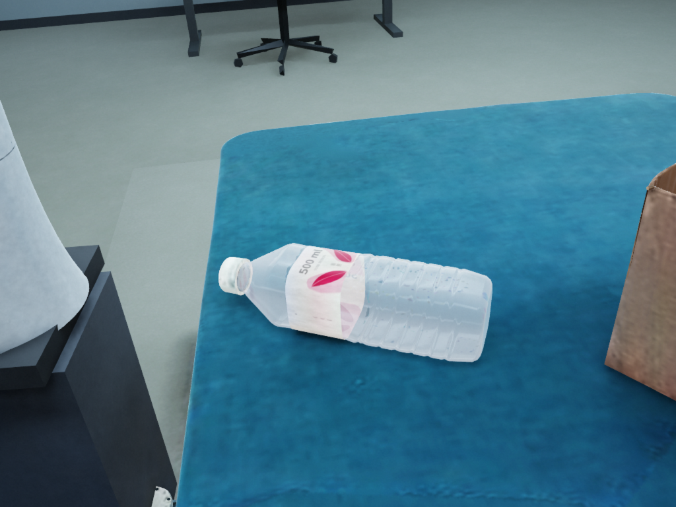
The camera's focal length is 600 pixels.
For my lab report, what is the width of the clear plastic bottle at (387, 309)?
~70 mm

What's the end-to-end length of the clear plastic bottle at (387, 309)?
~203 mm

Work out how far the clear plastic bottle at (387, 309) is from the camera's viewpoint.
~436 mm

